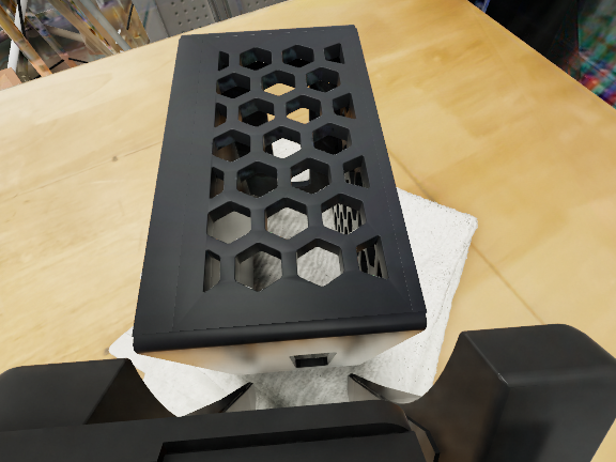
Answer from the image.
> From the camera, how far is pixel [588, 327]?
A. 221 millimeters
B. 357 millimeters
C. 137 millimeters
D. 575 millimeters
A
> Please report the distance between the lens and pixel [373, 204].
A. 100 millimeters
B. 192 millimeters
A
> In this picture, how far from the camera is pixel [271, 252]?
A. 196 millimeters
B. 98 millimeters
B
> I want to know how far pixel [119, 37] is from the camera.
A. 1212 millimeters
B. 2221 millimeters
A
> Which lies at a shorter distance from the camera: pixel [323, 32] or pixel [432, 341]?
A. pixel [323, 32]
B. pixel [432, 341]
A
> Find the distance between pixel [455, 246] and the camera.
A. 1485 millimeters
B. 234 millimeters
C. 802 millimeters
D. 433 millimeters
B
